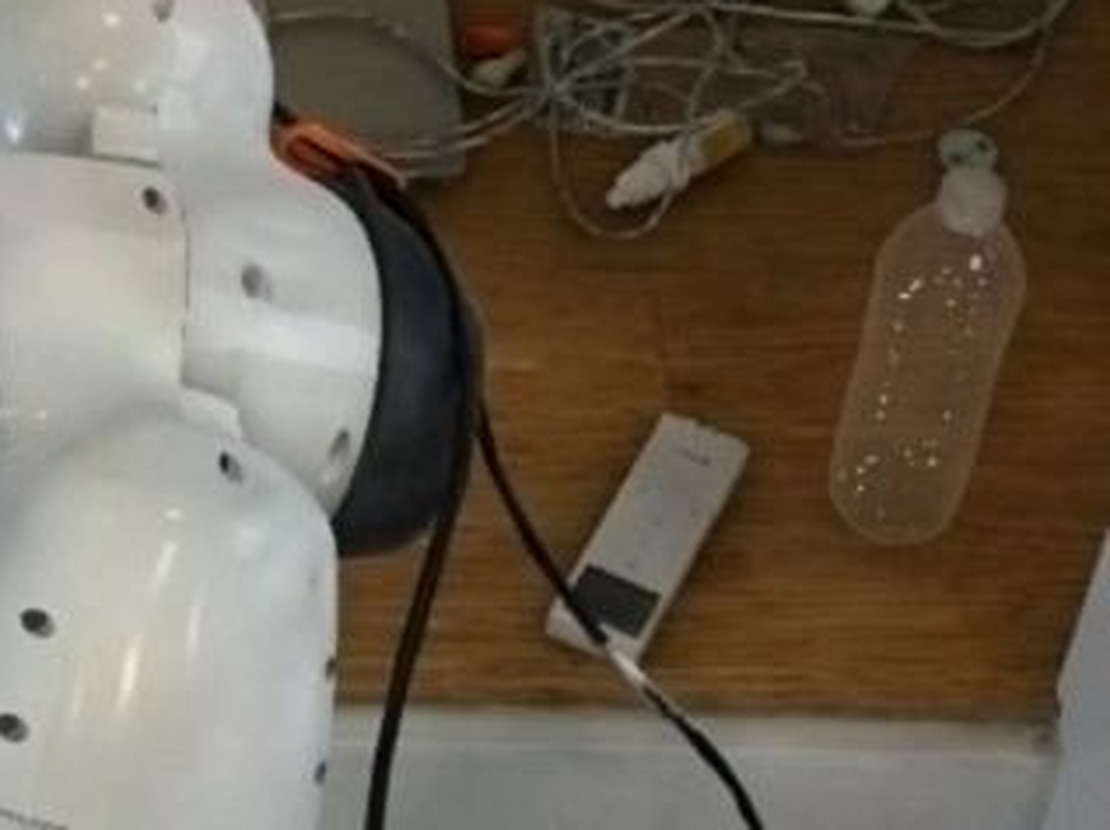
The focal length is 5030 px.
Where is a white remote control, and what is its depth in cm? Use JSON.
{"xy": [709, 467], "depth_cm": 218.5}
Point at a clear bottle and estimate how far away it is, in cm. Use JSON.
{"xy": [912, 443], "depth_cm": 213.2}
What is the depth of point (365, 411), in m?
1.475
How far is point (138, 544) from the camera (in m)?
1.380
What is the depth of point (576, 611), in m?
1.480
